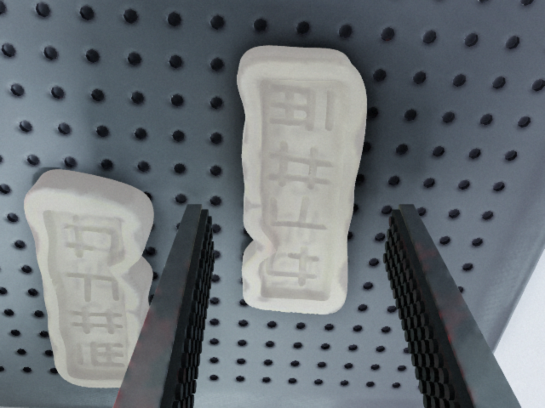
<question>For this image, determine the depth of the beige strip mould near (306, 206).</question>
<answer>Around 180 mm</answer>
<question>Find how much deeper the spot at pixel (254, 312) is than the spot at pixel (306, 184) in this image.</question>
<answer>Around 47 mm</answer>
<question>Is the spot at pixel (20, 331) or is the spot at pixel (254, 44) the farther one from the camera?</question>
<answer>The spot at pixel (20, 331)</answer>
